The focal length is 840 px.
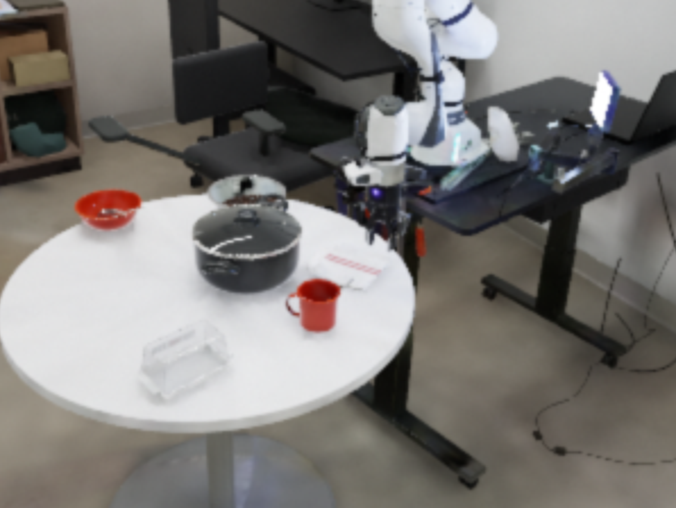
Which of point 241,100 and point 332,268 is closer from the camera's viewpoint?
point 332,268

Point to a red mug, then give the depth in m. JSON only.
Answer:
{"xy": [316, 316], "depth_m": 1.757}

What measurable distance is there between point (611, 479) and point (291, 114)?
1.884 m

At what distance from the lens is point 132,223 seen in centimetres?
216.6

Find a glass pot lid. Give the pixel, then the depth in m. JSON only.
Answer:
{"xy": [268, 234], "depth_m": 1.878}

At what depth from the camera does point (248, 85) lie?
11.302ft

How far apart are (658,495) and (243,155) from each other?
1.855 m

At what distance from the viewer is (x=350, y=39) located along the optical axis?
3581mm

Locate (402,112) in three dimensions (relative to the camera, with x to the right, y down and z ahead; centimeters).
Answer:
(13.6, -30.0, 175.2)

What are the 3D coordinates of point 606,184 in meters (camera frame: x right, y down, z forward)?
(0.812, -0.212, 2.524)

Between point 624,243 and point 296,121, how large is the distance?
137.8 cm

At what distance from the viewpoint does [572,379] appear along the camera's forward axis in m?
2.835

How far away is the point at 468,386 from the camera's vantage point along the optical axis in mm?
2793

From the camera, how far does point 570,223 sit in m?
2.831

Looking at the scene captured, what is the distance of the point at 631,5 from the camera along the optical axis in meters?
2.851

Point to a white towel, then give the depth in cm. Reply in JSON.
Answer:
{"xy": [332, 264], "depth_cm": 200.1}

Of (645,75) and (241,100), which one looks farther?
(241,100)

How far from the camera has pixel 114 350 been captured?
1.713 meters

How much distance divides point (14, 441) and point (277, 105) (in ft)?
5.683
